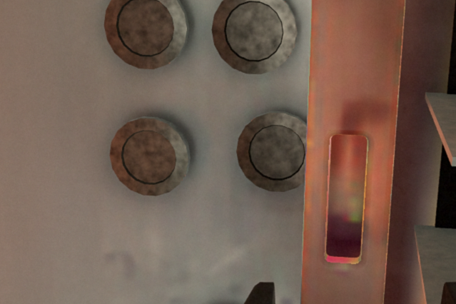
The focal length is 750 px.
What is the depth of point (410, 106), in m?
0.214
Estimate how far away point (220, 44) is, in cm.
21.1
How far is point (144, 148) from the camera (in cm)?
22.3
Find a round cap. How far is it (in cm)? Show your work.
Pixel: (158, 39)
Edge pixels: (105, 32), (188, 32)
Size in pixels = 188 - 105 = 83 px
True size ≈ 2.4 cm
Depth = focal length * true size / size in pixels = 750 * 2.4 / 83 = 21.7 cm
